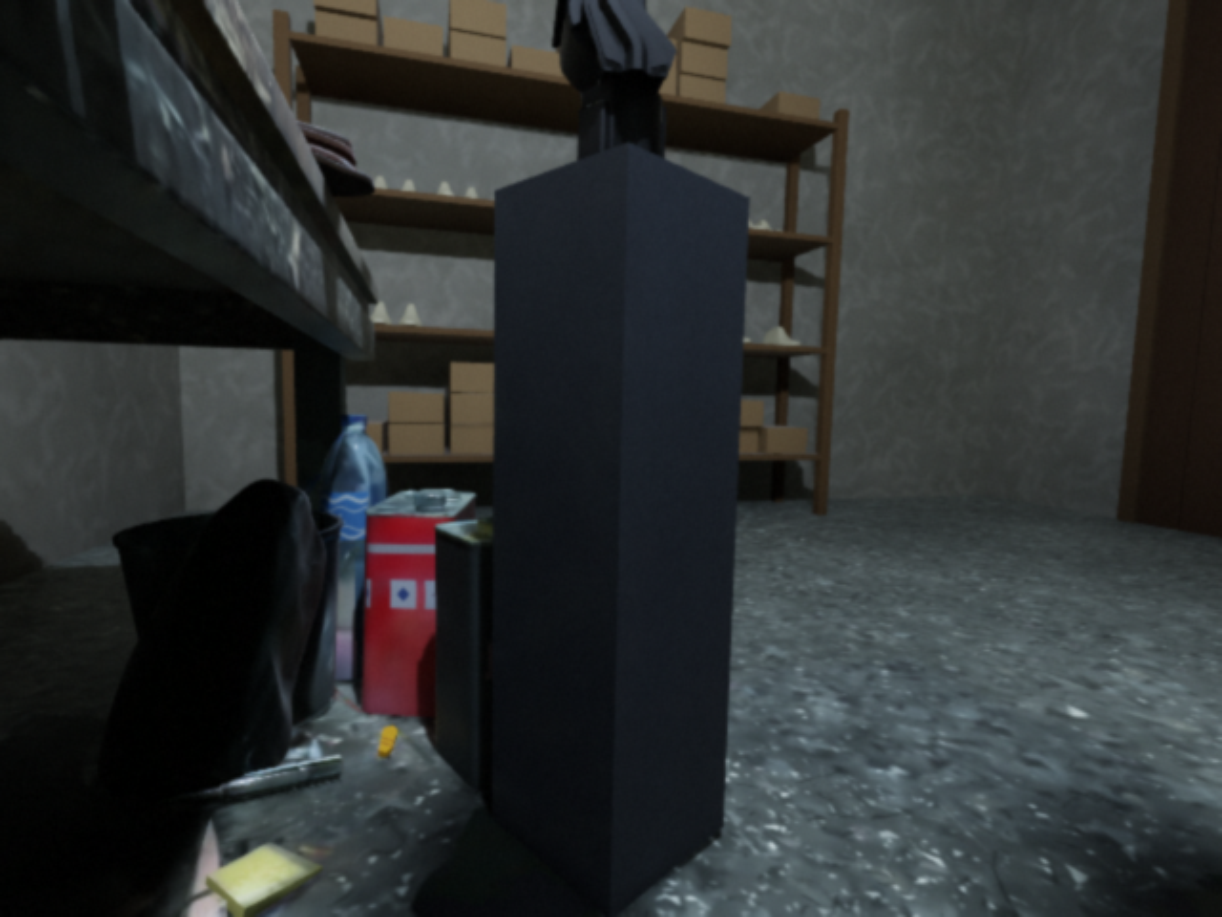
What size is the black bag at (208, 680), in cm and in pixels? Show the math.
True size ≈ 25.5 cm
Opposite edges: (185, 794), (248, 485)
Size in pixels = √((248 - 185)² + (794 - 485)²) = 315 px
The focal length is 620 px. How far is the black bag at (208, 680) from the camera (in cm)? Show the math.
Depth = focal length · true size / size in pixels = 620 · 25.5 / 315 = 50.2 cm
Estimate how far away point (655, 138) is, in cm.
46.5
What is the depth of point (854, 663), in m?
0.962
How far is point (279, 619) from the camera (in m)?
0.545
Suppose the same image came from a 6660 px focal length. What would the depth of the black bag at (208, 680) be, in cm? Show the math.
Depth = focal length · true size / size in pixels = 6660 · 25.5 / 315 = 539.1 cm
